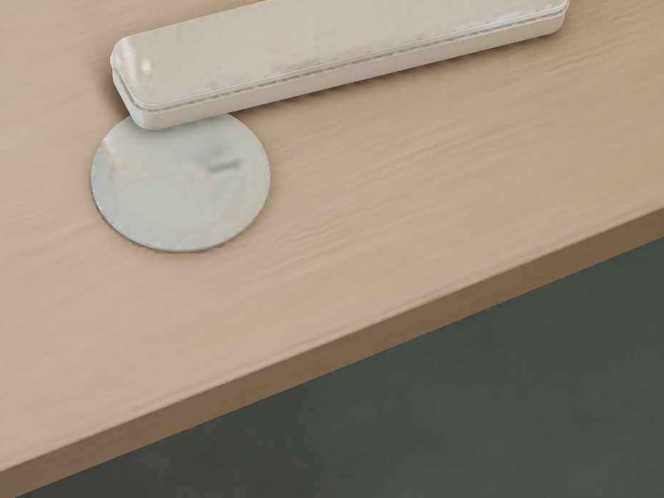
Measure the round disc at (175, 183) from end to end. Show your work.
True size ≈ 6.6 cm
Edge pixels: (91, 185), (269, 181)
Size in pixels = sqrt((269 - 91)^2 + (185 - 181)^2) = 178 px
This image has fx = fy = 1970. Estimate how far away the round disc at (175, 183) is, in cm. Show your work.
Distance from the camera = focal length * true size / size in pixels = 1970 * 6.6 / 178 = 73.0 cm
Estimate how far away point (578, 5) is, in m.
0.781
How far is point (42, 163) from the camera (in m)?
0.739
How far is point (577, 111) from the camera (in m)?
0.755
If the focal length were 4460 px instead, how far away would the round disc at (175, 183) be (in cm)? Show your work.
Distance from the camera = focal length * true size / size in pixels = 4460 * 6.6 / 178 = 165.4 cm
